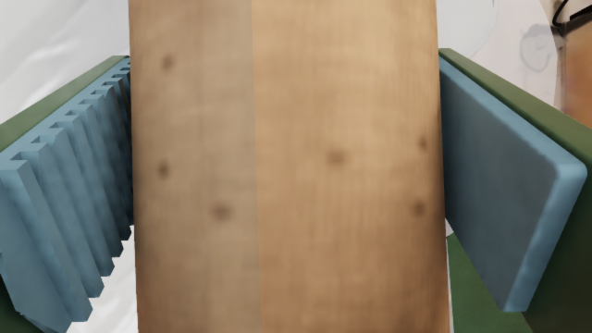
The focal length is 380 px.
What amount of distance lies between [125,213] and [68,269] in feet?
0.057

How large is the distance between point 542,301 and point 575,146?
0.064ft

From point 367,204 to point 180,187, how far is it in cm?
2.4

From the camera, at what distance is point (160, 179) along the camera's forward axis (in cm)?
5.1

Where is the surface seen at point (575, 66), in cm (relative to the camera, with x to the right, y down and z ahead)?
(84.2, -30.2, 114.1)

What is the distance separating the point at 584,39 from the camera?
111.4 cm

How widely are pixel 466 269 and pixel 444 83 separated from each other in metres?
0.954

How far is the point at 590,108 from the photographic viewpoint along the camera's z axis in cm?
108.3

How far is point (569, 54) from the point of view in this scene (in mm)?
1167

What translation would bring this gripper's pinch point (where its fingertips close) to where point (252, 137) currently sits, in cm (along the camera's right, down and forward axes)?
(-0.3, 0.9, -3.7)

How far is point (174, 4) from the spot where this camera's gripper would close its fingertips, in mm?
37

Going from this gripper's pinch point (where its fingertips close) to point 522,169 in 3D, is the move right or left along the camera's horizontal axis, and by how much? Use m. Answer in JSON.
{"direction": "right", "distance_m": 0.029}

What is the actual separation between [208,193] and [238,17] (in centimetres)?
2.2

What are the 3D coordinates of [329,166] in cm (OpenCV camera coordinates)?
(0.4, 0.0, 4.6)

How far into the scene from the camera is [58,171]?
0.150 feet

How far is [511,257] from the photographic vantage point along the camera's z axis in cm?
4.7

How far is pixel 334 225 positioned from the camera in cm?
4.6

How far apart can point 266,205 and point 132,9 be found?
38 millimetres

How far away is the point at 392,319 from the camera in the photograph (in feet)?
0.159

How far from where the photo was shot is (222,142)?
47 mm

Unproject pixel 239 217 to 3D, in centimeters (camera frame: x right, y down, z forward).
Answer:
(-0.7, 0.6, 4.6)
